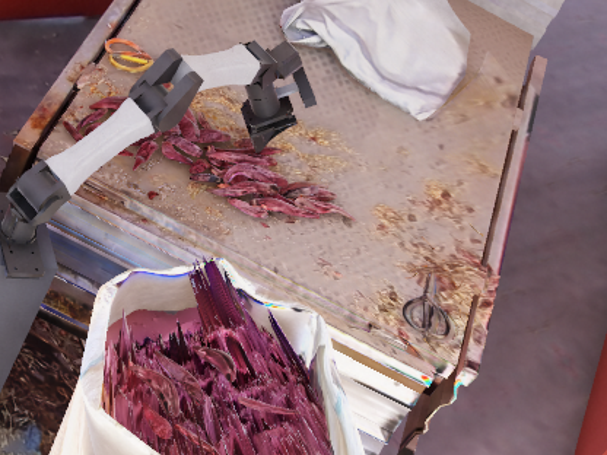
<question>which of the scissors at 444,315 and the white sack at 412,26 does the camera see from farther away</question>
<answer>white sack</answer>
<question>please estimate depth for the red chili at 153,416
I need it in m. Number only.</question>
<answer>2.60</answer>
<question>which is nearer, the spot at 172,309 or the spot at 396,92</question>
<answer>spot at 172,309</answer>
<question>How far apart, point to point, are the white sack at 412,26 and the red chili at 153,416, in m? Number only.</question>
<answer>1.51</answer>
<question>Which has the lower depth value, the spot at 136,344 or the spot at 431,409?</question>
<answer>spot at 136,344</answer>
